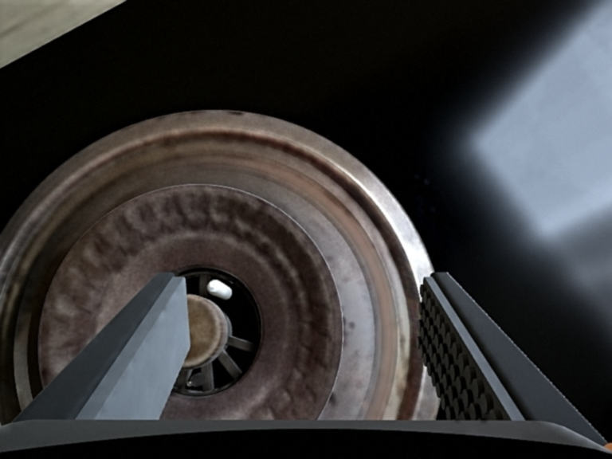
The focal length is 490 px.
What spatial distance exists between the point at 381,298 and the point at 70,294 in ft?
0.431

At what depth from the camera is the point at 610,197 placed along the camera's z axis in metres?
0.234

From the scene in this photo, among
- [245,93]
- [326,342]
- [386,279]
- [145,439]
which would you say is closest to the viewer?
[145,439]

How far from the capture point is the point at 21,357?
216 millimetres

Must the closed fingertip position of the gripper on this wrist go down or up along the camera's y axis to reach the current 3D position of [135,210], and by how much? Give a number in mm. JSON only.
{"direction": "up", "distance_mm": 27}

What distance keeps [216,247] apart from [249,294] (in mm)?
25

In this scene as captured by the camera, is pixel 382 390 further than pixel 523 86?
No

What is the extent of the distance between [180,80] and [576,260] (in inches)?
8.27

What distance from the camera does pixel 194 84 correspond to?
247mm

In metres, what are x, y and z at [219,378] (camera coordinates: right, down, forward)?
(-0.038, 0.066, 0.216)

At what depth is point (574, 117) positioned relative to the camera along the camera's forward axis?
0.796 feet

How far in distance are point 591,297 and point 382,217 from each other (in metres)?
0.102

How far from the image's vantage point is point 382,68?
24.9cm

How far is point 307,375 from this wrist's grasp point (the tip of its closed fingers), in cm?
7.2

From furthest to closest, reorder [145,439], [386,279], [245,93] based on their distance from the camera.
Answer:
[245,93] > [386,279] > [145,439]

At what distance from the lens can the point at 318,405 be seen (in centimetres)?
18.7

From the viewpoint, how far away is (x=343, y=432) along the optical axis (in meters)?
0.018

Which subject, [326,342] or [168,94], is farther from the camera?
[168,94]

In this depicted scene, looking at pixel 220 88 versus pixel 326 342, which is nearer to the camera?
pixel 326 342

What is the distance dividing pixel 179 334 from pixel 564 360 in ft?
0.588

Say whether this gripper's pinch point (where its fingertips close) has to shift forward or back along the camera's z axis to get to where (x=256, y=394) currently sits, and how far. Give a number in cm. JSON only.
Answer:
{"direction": "forward", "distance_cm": 6.4}

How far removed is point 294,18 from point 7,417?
23.0 cm

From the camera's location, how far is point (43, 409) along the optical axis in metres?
0.072

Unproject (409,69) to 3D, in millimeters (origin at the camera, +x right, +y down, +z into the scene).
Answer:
(52, -81, 249)

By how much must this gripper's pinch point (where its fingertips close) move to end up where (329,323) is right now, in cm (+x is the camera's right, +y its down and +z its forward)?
(1.0, 1.8, 6.2)

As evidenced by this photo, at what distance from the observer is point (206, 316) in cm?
18.7

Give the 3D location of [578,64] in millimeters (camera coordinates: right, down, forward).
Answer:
(138, -84, 249)
